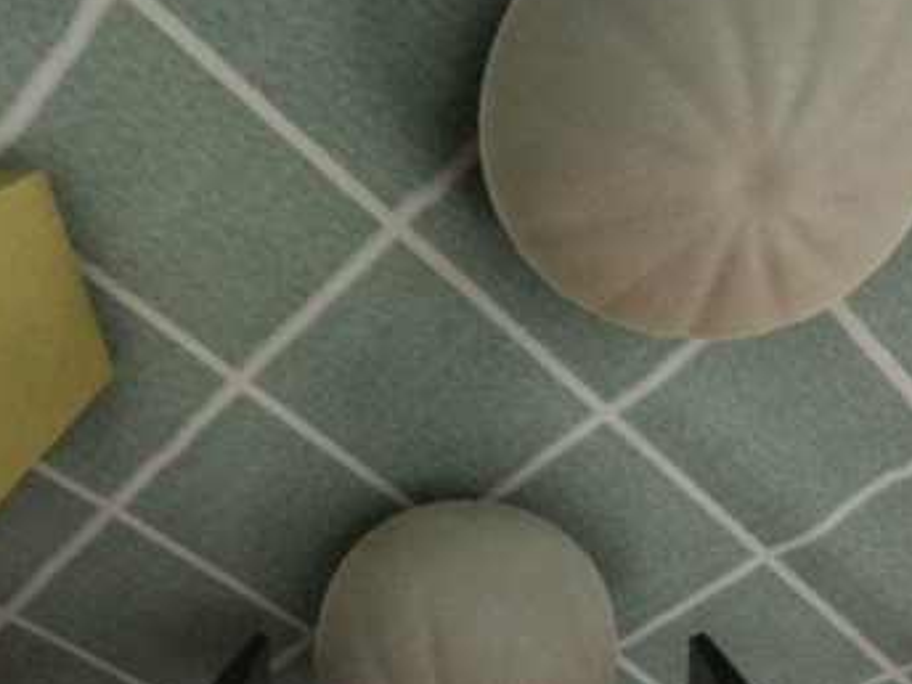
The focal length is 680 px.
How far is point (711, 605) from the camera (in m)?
0.14
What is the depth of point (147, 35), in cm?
8.8
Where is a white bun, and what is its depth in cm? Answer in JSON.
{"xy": [465, 597], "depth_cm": 9.9}
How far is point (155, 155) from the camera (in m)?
0.10
